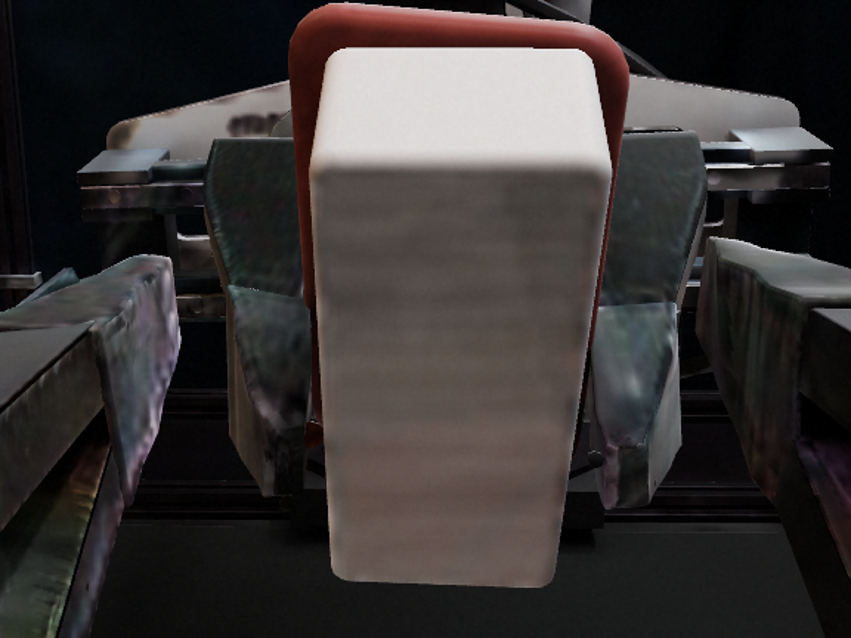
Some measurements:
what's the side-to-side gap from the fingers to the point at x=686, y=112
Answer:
61 mm right
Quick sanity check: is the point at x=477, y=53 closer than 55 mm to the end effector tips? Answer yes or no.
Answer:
yes
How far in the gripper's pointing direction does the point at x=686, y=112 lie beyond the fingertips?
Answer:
110 mm
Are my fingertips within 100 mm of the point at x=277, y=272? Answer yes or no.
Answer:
yes
